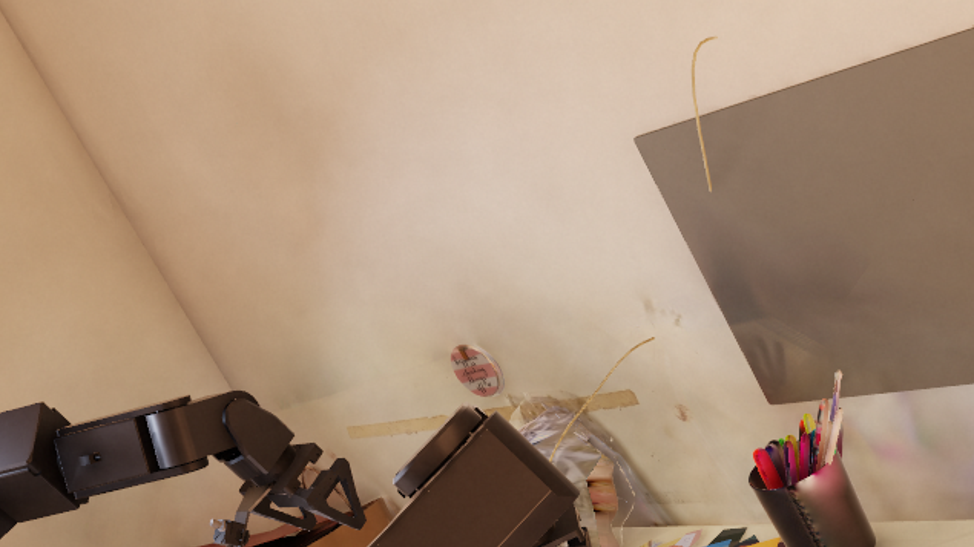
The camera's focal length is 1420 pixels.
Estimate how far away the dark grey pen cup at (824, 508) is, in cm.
129.2
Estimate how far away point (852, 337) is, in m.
1.278
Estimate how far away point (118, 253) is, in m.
2.036
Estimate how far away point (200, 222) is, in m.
1.925
